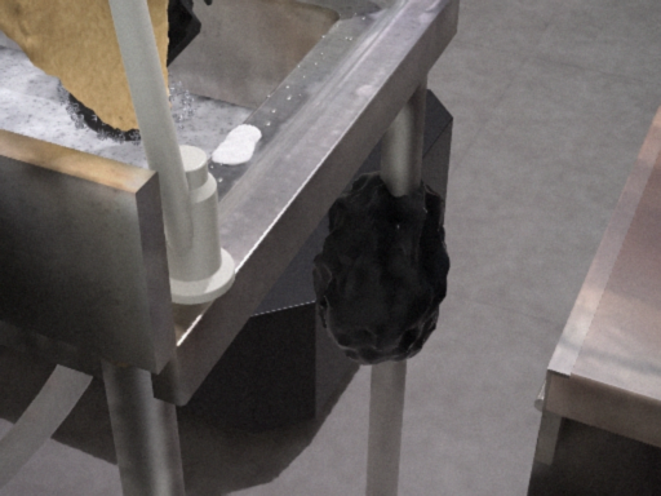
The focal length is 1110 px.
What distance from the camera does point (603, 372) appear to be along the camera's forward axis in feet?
1.469

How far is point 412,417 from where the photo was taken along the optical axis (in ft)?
5.096

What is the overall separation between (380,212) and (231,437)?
1.994ft

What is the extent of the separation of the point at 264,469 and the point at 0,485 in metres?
0.438

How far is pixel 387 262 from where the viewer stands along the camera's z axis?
1028 mm

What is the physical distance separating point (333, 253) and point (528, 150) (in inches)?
43.82

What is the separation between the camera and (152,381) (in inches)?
23.98

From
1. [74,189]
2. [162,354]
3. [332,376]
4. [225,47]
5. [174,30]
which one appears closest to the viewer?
[74,189]

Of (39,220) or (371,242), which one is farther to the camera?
(371,242)

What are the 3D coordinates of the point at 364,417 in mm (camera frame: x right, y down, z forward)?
(48, 238, 1552)

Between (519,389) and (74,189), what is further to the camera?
(519,389)

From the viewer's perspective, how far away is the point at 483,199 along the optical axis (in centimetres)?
196.1

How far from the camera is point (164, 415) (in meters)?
0.632

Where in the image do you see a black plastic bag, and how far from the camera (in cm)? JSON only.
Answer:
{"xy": [375, 240], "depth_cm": 101.3}

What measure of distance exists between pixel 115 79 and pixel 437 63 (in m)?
1.820

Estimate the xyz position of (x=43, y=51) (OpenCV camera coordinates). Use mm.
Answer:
(-151, -104, 583)

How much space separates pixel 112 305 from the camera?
0.551 meters

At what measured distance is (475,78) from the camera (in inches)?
90.30
